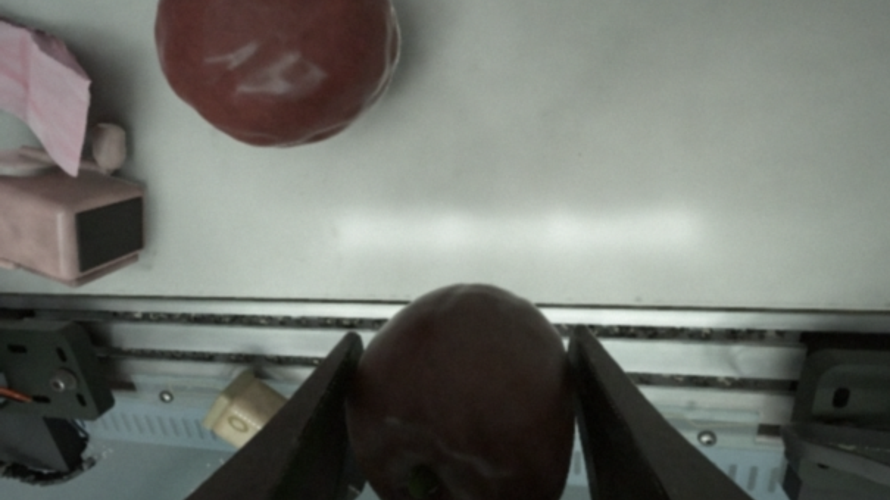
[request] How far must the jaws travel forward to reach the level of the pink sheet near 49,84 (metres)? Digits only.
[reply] 0.107
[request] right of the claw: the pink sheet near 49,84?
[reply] no
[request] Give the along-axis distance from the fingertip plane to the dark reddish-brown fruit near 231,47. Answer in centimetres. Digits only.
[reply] 4.8
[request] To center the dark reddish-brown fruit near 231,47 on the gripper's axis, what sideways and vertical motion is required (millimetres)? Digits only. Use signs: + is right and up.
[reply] -69, 68
